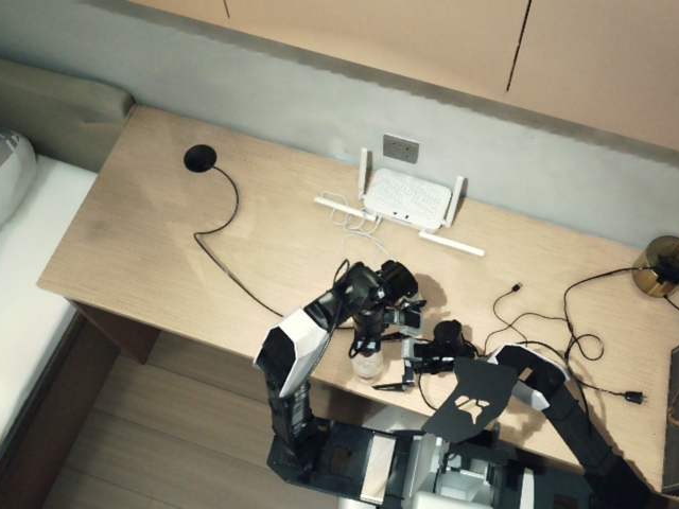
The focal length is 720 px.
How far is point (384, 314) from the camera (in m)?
1.310
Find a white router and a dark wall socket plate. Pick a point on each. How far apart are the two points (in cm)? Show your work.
White router: pixel (419, 205), depth ≈ 177.4 cm
Dark wall socket plate: pixel (400, 147), depth ≈ 169.8 cm
Offset across the image ≈ 13.8 cm
Depth offset = 177.4 - 169.8 = 7.6 cm
Distance = sqrt(offset across the image^2 + depth offset^2) = sqrt(13.8^2 + 7.6^2) = 15.8 cm
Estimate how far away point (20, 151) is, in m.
2.071
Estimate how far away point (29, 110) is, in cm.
203.7
